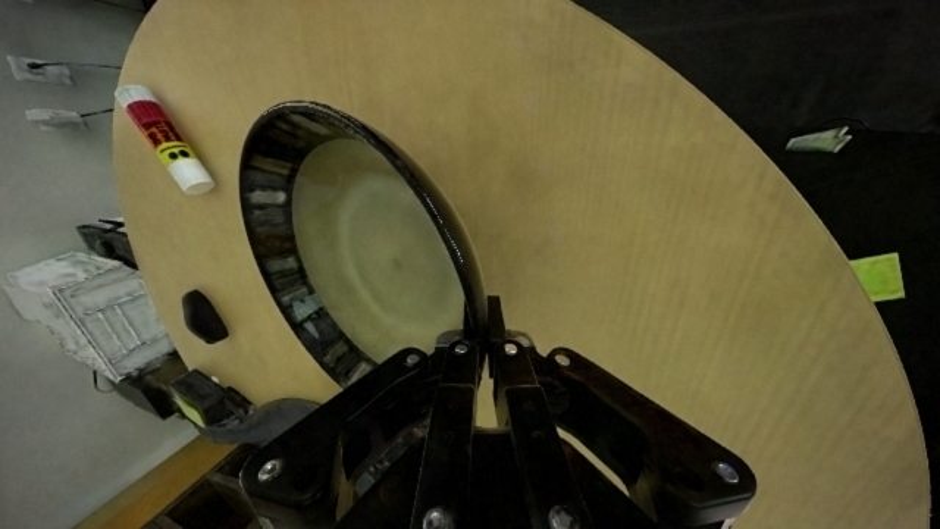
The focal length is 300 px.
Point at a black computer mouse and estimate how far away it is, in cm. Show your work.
Position in the image: (203, 318)
Edge pixels: (185, 294), (216, 342)
Size in pixels = sqrt((216 - 185)^2 + (342 - 294)^2) = 57 px
Actual size ≈ 8.9 cm
Distance from the camera = focal length * actual size / size in pixels = 300 * 8.9 / 57 = 46.8 cm
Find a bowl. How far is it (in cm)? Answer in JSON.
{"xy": [354, 216], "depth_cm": 21.8}
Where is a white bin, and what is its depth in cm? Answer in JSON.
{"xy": [71, 285], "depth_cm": 86.8}
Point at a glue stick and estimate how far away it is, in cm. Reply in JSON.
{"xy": [149, 108], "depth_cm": 31.4}
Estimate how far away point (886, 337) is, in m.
0.151
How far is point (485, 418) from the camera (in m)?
0.307
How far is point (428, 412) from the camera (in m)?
0.114
